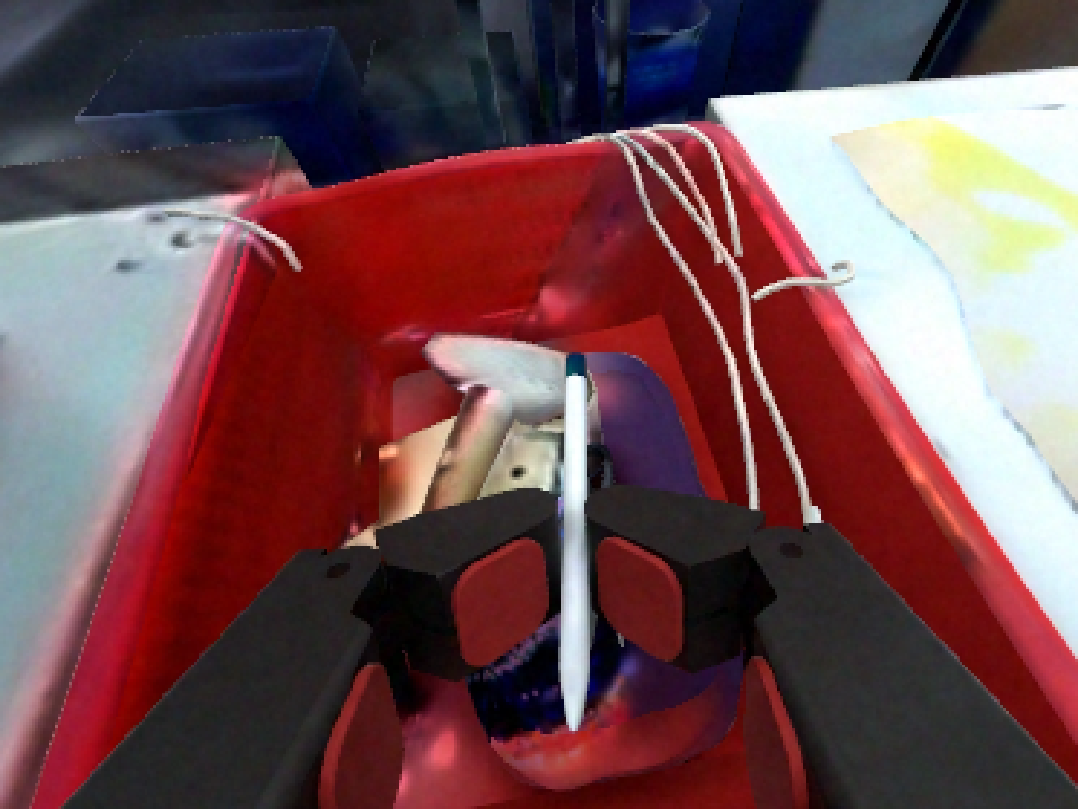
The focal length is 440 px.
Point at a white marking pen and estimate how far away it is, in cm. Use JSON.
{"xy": [576, 596], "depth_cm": 14.1}
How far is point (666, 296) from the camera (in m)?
0.37
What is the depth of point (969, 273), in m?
0.23
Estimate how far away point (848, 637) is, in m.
0.09
